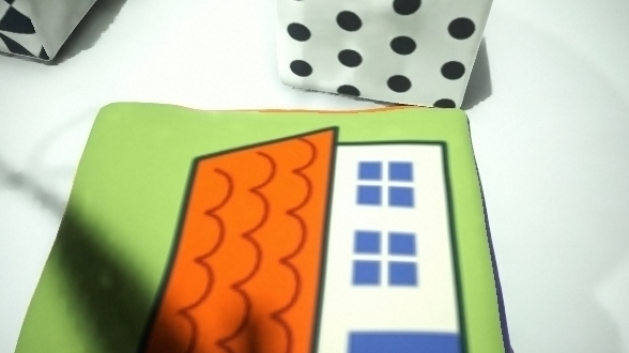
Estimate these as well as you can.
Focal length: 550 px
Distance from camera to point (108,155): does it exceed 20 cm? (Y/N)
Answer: N
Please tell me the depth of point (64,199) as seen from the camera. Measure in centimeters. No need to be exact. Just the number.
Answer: 20
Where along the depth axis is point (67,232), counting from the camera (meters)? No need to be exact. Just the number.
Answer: 0.10
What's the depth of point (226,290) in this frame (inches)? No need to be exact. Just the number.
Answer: 3
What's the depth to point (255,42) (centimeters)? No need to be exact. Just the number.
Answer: 25
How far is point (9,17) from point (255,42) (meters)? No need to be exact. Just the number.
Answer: 0.10
